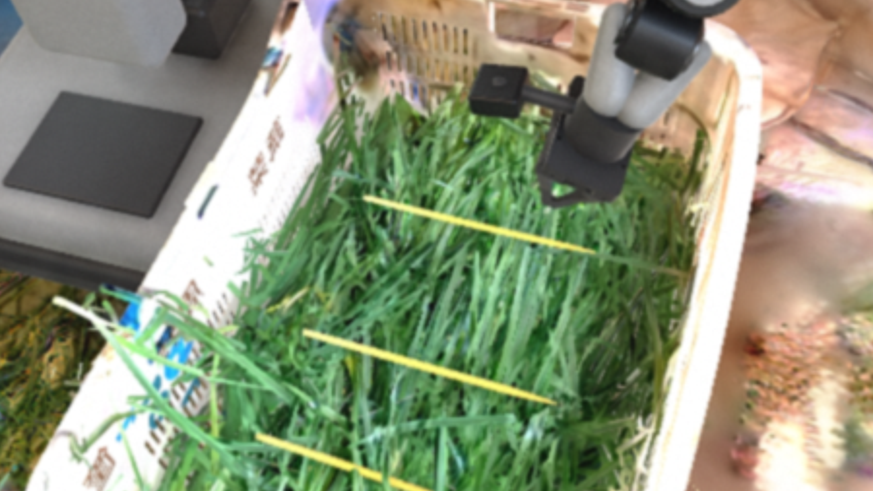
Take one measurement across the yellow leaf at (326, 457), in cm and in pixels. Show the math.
Physical size ≈ 12.0 cm
Edges: (256, 434), (382, 477)
Size in the image = √((382 - 256)² + (477 - 434)²) = 133 px
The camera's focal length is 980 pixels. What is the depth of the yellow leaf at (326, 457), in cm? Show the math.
Depth = focal length · physical size / size in the image = 980 · 12.0 / 133 = 88.4 cm
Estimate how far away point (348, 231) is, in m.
1.072
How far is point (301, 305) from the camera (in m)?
0.991
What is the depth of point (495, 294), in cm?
93.7
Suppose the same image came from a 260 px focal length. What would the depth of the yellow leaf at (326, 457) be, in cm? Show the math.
Depth = focal length · physical size / size in the image = 260 · 12.0 / 133 = 23.5 cm
